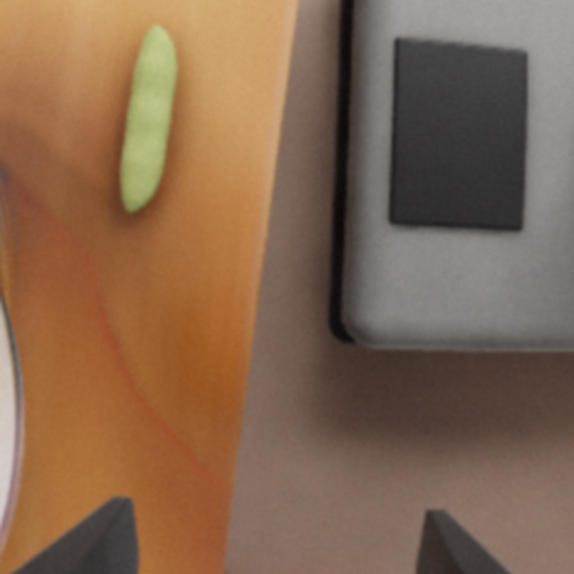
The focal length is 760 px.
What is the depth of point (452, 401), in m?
1.01
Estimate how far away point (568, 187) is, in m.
0.80
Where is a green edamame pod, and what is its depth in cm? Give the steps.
Location: (152, 56)
Opposite edges: (136, 208), (160, 29)
Size in the image = sqrt((160 - 136)^2 + (208 - 29)^2) = 181 px
Real size: about 5.3 cm
Depth = focal length * real size / size in the image = 760 * 5.3 / 181 = 22.3 cm
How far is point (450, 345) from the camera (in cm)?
82.4
